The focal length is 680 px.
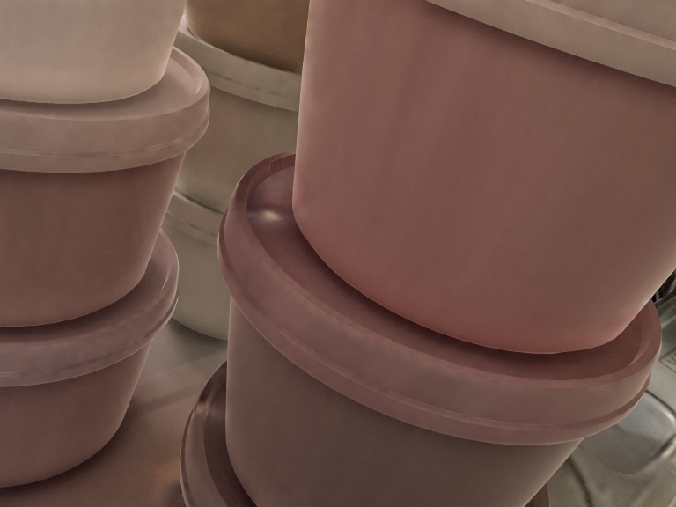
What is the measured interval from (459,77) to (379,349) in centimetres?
5.2

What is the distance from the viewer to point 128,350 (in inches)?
9.35

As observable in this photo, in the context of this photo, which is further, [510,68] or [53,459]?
[53,459]

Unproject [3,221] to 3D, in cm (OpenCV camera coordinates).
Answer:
(-9.2, -0.9, 19.3)

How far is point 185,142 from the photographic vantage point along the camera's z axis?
0.698 ft

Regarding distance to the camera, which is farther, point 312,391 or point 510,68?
point 312,391

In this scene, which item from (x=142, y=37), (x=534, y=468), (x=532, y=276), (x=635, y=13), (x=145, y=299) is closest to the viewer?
(x=635, y=13)

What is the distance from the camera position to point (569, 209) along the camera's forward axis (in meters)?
0.118

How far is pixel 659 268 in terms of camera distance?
0.135m

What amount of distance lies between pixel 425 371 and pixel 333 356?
1.9 cm

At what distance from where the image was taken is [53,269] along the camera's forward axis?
0.689 ft

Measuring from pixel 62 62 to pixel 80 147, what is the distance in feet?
0.077

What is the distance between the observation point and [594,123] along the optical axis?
10.8 centimetres

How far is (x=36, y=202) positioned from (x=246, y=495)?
9.9 centimetres

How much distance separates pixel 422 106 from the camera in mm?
118

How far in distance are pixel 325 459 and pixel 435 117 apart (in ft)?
0.269

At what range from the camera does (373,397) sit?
0.133 meters

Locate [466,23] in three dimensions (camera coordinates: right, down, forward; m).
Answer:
(0.020, -0.037, 0.107)

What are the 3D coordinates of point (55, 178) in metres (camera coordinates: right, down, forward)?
(-0.077, -0.020, 0.189)

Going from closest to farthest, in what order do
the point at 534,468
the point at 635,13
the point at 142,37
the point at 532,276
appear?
the point at 635,13, the point at 532,276, the point at 534,468, the point at 142,37

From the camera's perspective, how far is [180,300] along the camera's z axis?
351 mm

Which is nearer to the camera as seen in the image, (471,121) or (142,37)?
(471,121)
